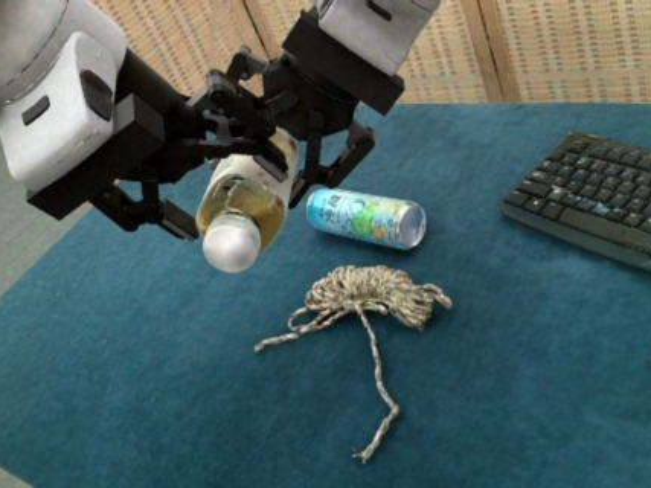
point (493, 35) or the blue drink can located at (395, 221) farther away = point (493, 35)
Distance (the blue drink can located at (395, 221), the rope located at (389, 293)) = 9.7 centimetres
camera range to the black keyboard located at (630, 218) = 74.8 centimetres
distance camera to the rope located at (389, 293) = 78.3 centimetres
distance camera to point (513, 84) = 131.7 centimetres
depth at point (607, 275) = 73.1 centimetres
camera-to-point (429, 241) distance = 87.2 centimetres
